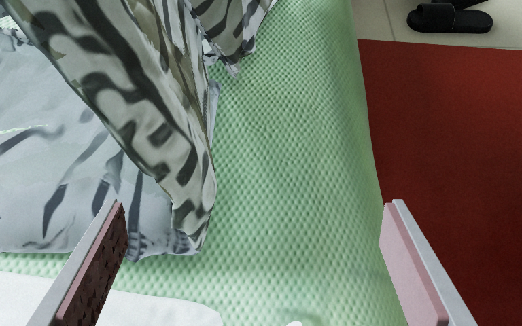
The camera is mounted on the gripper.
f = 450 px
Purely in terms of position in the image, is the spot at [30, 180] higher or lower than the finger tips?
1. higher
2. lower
1.

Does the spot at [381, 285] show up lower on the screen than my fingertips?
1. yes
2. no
1.

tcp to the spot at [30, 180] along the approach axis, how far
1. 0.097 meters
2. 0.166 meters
2.

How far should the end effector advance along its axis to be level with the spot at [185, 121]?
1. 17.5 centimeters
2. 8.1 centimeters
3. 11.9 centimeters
3.

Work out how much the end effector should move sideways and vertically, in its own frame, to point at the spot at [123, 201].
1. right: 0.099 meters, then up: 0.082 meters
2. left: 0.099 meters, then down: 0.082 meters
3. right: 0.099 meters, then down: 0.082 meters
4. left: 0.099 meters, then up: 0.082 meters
2.

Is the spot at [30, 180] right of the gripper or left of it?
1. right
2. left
2.

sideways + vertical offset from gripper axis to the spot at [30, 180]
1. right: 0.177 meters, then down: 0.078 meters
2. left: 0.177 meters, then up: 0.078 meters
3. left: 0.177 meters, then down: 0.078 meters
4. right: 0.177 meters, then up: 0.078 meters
3.

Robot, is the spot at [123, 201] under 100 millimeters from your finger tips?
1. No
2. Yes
1.

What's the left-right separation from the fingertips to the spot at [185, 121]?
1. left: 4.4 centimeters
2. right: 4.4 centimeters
1.

